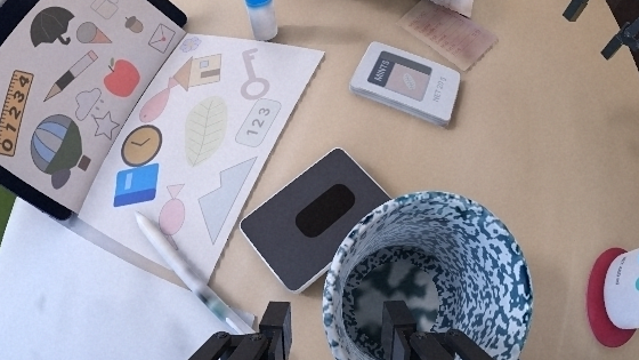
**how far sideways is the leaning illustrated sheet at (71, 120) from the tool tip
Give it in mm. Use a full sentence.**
For the fingers to line up with the leaning illustrated sheet at (71, 120), the hand should shift 231 mm left.

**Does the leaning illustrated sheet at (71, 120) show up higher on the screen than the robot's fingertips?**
Yep.

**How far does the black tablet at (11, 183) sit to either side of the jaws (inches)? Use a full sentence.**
The lateral shift required before the jaws line up with the black tablet at (11, 183) is 10.5 in left.

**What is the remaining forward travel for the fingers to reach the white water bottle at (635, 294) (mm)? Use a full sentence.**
In the gripper's forward direction, the gap from the tips to the white water bottle at (635, 294) measures 31 mm.

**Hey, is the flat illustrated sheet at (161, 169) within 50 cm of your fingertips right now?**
yep

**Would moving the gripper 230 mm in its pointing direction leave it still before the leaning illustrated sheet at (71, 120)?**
nope

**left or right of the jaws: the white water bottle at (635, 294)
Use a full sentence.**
To center on the white water bottle at (635, 294), the arm must translate right.

